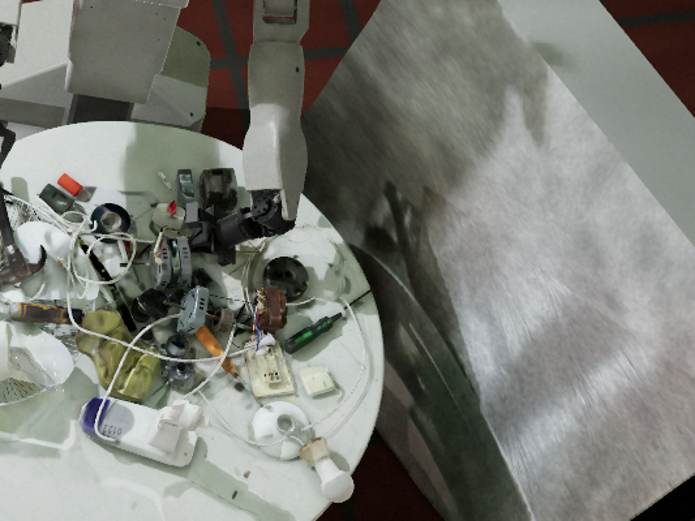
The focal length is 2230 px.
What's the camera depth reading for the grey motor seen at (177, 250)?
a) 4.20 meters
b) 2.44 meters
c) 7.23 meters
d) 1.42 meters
a)
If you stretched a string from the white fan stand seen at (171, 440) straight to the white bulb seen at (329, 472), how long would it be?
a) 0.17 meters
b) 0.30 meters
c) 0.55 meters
b)
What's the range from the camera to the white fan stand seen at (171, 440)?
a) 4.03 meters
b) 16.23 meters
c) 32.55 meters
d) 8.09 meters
a)
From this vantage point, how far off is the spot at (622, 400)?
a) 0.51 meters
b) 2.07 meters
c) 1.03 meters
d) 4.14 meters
d)
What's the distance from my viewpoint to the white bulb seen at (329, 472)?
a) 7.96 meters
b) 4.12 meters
b)
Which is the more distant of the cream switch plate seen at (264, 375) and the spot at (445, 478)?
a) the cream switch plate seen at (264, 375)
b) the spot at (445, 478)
b)
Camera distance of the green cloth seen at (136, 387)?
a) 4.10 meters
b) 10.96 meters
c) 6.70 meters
a)
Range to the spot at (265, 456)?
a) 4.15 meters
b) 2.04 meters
a)
